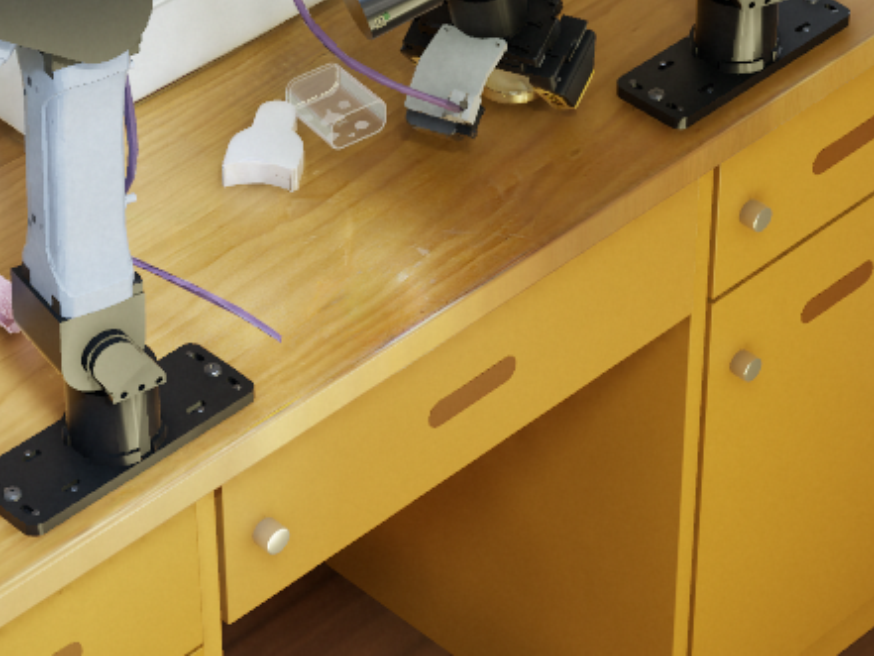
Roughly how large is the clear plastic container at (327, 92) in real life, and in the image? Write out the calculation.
Physical size ~ 6.8 cm
Edges: (301, 75), (370, 134)
Size in pixels = sqrt((370 - 301)**2 + (134 - 75)**2) = 91 px
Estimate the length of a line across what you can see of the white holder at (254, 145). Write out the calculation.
Physical size ~ 5.4 cm
Edges: (230, 141), (303, 148)
Size in pixels = sqrt((303 - 230)**2 + (148 - 141)**2) = 73 px
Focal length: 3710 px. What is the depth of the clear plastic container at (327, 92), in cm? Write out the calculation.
Distance = focal length * physical size / size in pixels = 3710 * 6.8 / 91 = 277.2 cm
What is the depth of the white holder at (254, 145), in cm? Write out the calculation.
Distance = focal length * physical size / size in pixels = 3710 * 5.4 / 73 = 274.4 cm
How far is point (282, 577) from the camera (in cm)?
262.4
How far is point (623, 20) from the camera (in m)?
2.87
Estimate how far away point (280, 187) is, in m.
2.70
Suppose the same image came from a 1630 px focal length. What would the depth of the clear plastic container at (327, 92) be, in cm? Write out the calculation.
Distance = focal length * physical size / size in pixels = 1630 * 6.8 / 91 = 121.8 cm
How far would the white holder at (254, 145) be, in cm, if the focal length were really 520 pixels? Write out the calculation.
Distance = focal length * physical size / size in pixels = 520 * 5.4 / 73 = 38.5 cm
